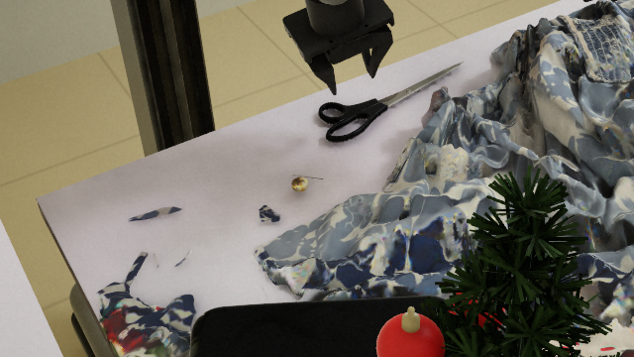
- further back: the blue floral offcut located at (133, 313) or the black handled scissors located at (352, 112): the black handled scissors
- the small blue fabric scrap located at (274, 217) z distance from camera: 997 millimeters
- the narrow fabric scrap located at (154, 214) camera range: 1012 millimeters
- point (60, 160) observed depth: 2378 millimeters
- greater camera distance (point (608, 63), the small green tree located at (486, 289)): point (608, 63)
